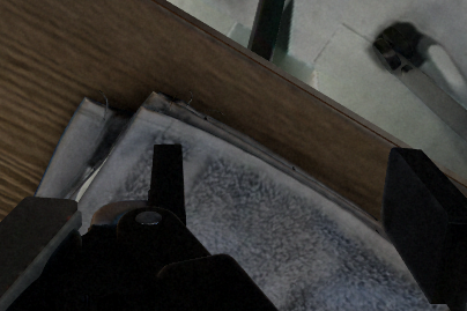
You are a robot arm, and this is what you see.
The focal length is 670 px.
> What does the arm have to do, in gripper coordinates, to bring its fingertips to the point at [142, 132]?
Left 3.9 centimeters, then down 2.2 centimeters, then forward 9.0 centimeters.
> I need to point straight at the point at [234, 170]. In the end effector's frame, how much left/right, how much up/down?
Left 0.1 centimeters, then down 4.1 centimeters.
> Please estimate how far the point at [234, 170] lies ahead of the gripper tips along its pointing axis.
9.4 centimeters.
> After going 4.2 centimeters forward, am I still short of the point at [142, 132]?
Yes.
